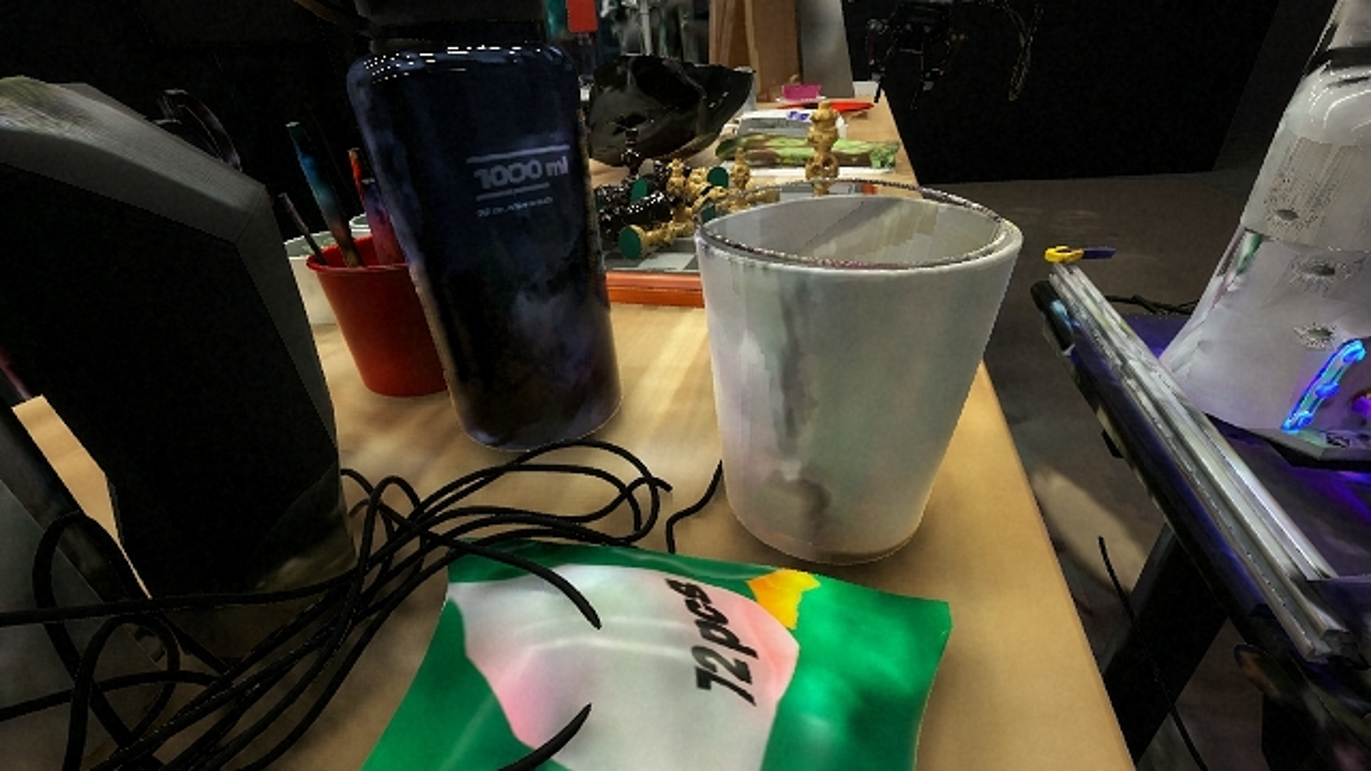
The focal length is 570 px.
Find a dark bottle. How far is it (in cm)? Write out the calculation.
Location: (549, 352)
Opposite edges: (432, 23), (590, 432)
Size in the image = √((590 - 432)² + (432 - 23)²) = 438 px
Actual size ≈ 18.1 cm
Distance = focal length × actual size / size in the image = 570 × 18.1 / 438 = 23.6 cm
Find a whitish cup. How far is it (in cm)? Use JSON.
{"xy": [887, 236], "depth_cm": 22.5}
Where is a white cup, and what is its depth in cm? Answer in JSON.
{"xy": [800, 348], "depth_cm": 16.3}
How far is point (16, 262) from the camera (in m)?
0.116
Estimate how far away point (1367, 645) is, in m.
0.274
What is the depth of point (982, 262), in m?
0.146
